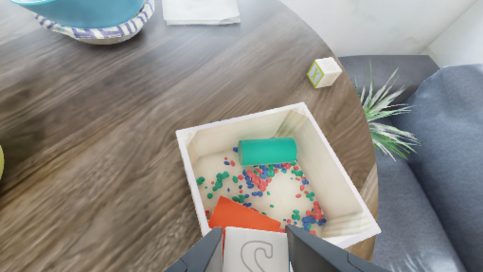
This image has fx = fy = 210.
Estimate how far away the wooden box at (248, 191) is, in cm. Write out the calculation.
Physical size ≈ 13.3 cm
Edge pixels: (194, 204), (344, 170)
Size in the image = √((344 - 194)² + (204 - 170)²) = 154 px
Depth = focal length × physical size / size in the image = 210 × 13.3 / 154 = 18.1 cm
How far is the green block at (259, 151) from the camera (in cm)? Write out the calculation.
Physical size ≈ 6.3 cm
Edge pixels: (237, 153), (296, 148)
Size in the image = √((296 - 237)² + (153 - 148)²) = 59 px
Depth = focal length × physical size / size in the image = 210 × 6.3 / 59 = 22.4 cm
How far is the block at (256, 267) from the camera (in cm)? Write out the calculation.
Physical size ≈ 3.0 cm
Edge pixels: (222, 266), (289, 269)
Size in the image = √((289 - 222)² + (269 - 266)²) = 67 px
Depth = focal length × physical size / size in the image = 210 × 3.0 / 67 = 9.4 cm
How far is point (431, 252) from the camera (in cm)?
84.4
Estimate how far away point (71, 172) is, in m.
0.217
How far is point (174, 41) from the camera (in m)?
0.322
